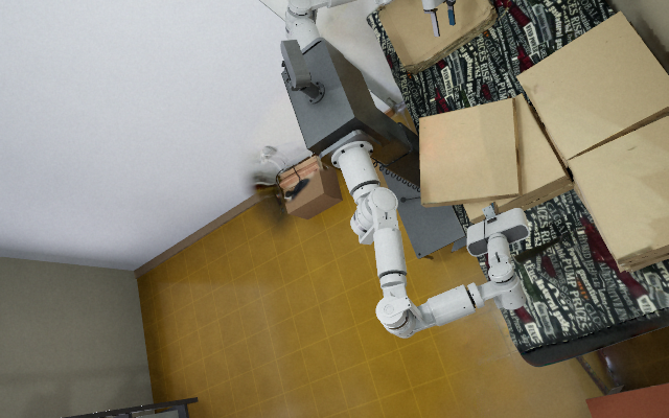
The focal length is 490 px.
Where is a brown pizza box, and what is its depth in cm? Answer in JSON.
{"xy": [463, 162], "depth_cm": 161.3}
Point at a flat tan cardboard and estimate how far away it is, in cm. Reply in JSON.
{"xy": [485, 21], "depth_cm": 184.0}
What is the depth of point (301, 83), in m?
1.304
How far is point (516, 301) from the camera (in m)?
1.170
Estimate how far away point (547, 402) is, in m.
2.209
